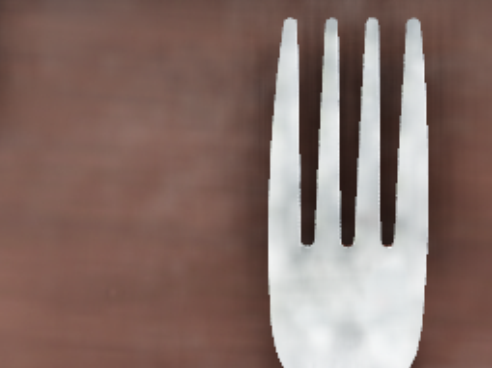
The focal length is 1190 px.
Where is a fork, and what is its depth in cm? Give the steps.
Position in the image: (371, 293)
Endpoints: (270, 286), (423, 286)
Size in pixels = 423 - 270 = 153 px
Real size ≈ 2.6 cm
Distance = focal length * real size / size in pixels = 1190 * 2.6 / 153 = 20.2 cm
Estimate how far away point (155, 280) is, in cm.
20.4
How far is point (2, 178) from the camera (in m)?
0.200
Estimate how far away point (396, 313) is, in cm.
20.2
